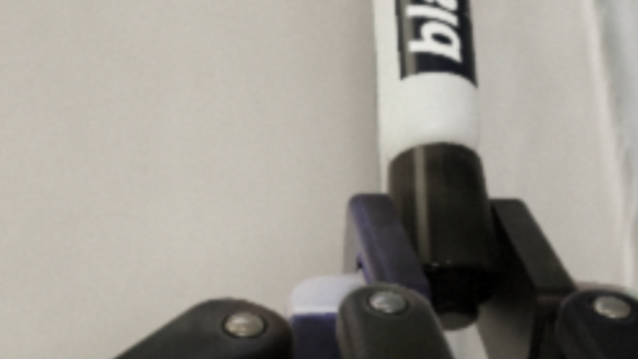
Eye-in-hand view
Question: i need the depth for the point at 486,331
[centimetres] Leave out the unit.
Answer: 16.1

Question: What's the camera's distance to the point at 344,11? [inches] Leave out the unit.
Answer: 9.0

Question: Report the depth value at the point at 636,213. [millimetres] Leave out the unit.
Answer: 203

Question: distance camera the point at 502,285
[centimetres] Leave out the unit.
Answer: 15.2

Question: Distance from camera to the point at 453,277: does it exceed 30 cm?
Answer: No.

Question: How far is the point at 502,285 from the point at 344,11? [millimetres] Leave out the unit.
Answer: 96

